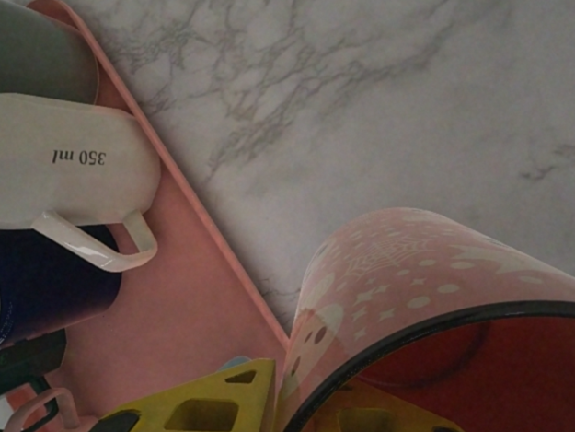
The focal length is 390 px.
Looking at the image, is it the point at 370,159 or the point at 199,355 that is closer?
the point at 370,159

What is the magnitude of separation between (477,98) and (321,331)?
7.33 inches

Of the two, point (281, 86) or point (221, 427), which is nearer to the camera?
point (221, 427)

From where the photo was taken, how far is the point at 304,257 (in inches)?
9.95

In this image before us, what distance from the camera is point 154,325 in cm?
29.5

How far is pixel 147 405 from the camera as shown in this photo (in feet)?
0.216

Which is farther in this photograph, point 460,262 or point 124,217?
point 124,217

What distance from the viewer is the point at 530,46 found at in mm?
201

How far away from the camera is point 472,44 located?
0.687 ft

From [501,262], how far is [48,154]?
0.701ft

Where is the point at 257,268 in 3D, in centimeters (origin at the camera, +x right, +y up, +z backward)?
(-2.1, -3.6, -26.5)

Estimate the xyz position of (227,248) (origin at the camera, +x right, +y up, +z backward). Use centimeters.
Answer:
(-4.1, -2.2, -26.3)

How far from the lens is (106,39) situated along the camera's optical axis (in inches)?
11.44

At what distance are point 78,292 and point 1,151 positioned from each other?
0.378 ft

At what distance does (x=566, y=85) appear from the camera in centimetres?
19.6

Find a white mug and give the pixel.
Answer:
[8, 171]

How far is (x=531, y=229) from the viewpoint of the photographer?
0.678 ft

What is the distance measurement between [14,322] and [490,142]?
0.292 metres
